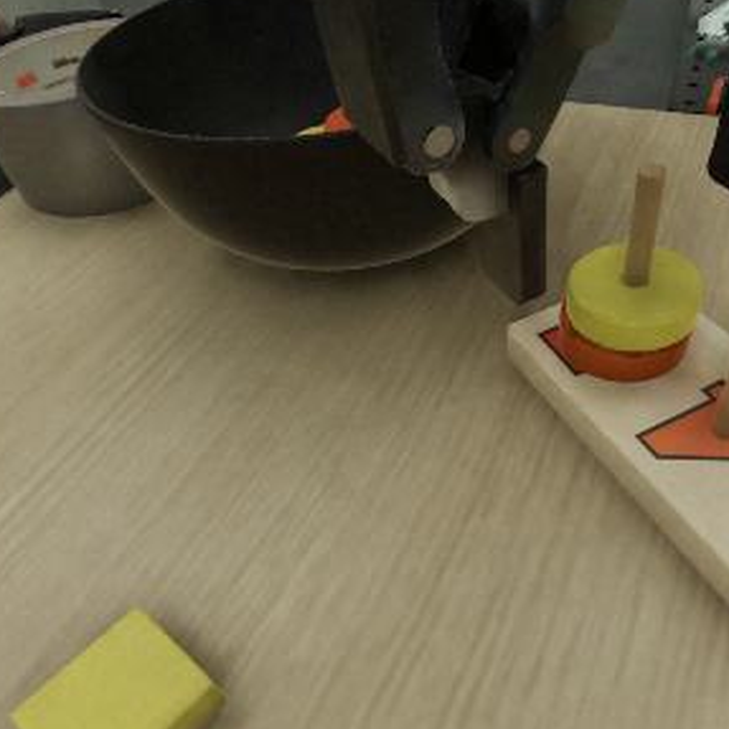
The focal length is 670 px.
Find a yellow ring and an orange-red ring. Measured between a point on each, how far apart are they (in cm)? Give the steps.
Yellow ring: pixel (641, 323), depth ≈ 17.0 cm
Orange-red ring: pixel (595, 364), depth ≈ 18.3 cm
Difference in the image plane ≈ 1.3 cm
Depth difference = 18.3 - 17.0 = 1.3 cm
Straight-line distance = √(difference in the image plane² + depth difference²) = √(1.3² + 1.3²) = 1.8 cm
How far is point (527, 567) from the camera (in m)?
0.165
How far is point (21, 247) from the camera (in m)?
0.280
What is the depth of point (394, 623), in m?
0.158
